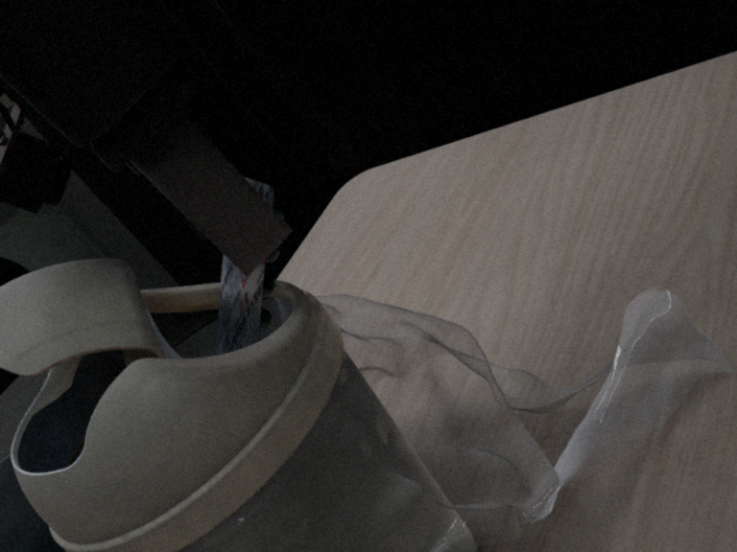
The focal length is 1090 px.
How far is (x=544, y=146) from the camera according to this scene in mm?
753

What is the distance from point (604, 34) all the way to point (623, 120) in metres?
1.072

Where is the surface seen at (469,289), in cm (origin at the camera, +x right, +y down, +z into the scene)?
(6.1, 0.8, 65.8)

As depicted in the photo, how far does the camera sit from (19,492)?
137.1 cm

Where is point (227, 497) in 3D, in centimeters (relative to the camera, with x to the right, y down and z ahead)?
(-4.8, 7.5, 37.1)

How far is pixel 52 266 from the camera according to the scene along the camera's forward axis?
40.7cm

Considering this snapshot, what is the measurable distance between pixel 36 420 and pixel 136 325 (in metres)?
0.098

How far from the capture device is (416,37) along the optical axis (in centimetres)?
188.0

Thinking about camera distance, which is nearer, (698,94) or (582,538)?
(582,538)

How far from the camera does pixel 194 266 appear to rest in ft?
6.139

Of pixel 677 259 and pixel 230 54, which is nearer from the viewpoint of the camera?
pixel 677 259

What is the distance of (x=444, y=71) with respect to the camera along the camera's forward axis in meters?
1.908

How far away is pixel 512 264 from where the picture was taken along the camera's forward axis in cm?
65.2

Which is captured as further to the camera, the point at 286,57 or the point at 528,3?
the point at 286,57

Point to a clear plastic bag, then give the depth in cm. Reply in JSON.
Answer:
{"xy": [451, 487], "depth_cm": 43.0}

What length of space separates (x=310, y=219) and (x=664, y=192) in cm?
156.5

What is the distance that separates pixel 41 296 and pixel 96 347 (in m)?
0.032

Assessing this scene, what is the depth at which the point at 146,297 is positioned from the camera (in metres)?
0.464
